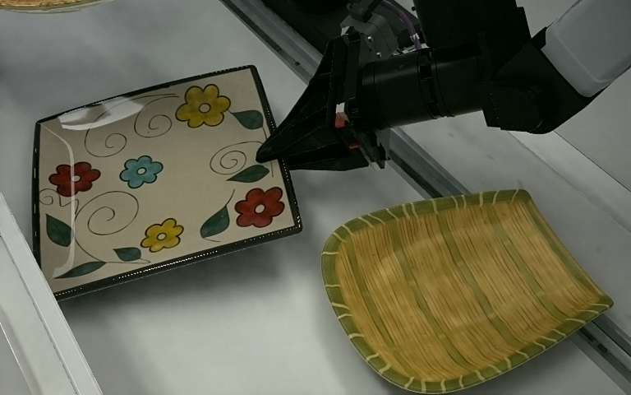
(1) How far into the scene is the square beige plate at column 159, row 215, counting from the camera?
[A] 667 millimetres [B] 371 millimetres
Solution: [A]
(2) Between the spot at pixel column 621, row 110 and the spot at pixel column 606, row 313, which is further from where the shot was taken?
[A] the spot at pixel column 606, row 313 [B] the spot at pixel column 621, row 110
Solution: [B]
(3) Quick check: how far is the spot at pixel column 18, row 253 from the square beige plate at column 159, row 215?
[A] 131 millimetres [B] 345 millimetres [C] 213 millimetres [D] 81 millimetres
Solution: [C]
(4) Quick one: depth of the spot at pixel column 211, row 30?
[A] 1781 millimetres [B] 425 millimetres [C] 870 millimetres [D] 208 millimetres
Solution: [C]
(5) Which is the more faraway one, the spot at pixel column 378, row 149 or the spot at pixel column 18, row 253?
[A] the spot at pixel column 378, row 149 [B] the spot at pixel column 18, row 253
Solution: [A]
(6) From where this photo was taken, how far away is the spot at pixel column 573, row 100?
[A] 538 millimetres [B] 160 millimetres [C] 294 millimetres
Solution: [A]
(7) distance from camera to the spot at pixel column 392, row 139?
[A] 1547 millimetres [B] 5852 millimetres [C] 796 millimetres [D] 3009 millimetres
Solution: [C]
